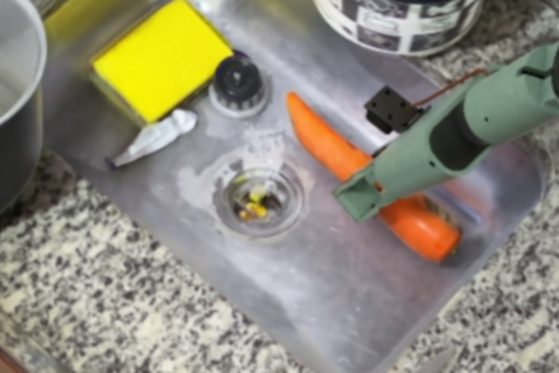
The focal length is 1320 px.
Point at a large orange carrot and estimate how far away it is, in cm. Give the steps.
Position in the image: (416, 215)
Edge pixels: (407, 244), (441, 205)
Span in pixels = sqrt((441 - 407)^2 + (244 - 205)^2) = 52 px
True span: about 4.3 cm
Distance = focal length * true span / span in pixels = 1320 * 4.3 / 52 = 109.2 cm
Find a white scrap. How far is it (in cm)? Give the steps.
Position in the image: (157, 135)
Edge pixels: (109, 163), (194, 114)
Span in pixels = sqrt((194 - 109)^2 + (163 - 114)^2) = 98 px
True span: about 9.0 cm
Distance = focal length * true span / span in pixels = 1320 * 9.0 / 98 = 121.2 cm
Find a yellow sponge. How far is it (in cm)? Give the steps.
Position in the image: (183, 61)
Edge pixels: (116, 104), (208, 26)
Span in pixels = sqrt((208 - 116)^2 + (104 - 26)^2) = 121 px
True span: about 11.0 cm
Distance = focal length * true span / span in pixels = 1320 * 11.0 / 121 = 120.0 cm
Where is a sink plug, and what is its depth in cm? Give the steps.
Position in the image: (247, 85)
Edge pixels: (226, 114), (253, 63)
Span in pixels = sqrt((253 - 226)^2 + (114 - 63)^2) = 58 px
True span: about 5.1 cm
Distance = focal length * true span / span in pixels = 1320 * 5.1 / 58 = 116.1 cm
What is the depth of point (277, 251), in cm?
113.4
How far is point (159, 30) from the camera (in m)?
1.187
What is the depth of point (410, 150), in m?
0.939
